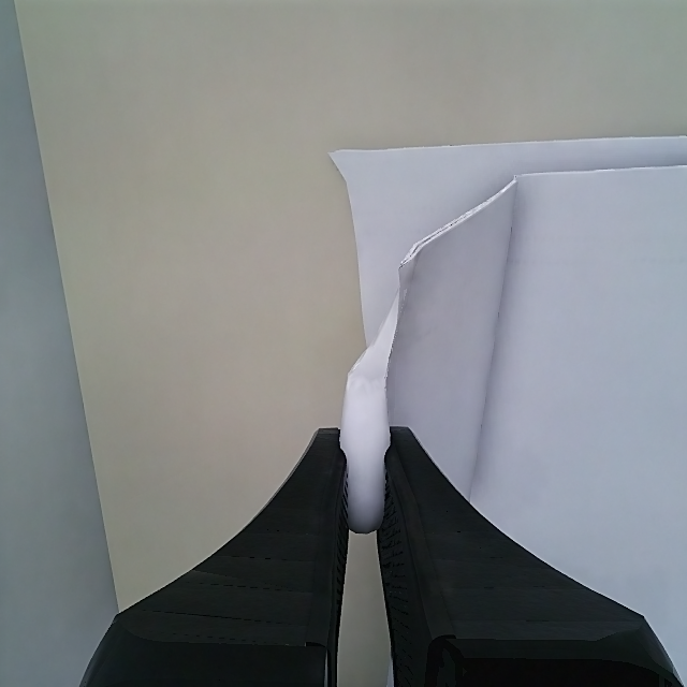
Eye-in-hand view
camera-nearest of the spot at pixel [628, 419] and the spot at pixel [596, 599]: the spot at pixel [596, 599]
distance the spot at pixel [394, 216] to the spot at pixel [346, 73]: 4.3 cm
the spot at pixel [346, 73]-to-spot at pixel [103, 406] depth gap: 9.3 cm
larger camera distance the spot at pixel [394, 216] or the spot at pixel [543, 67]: the spot at pixel [394, 216]
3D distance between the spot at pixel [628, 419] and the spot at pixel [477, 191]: 8.1 cm
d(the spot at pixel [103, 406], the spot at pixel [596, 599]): 24.3 cm
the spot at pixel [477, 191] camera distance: 17.0 cm
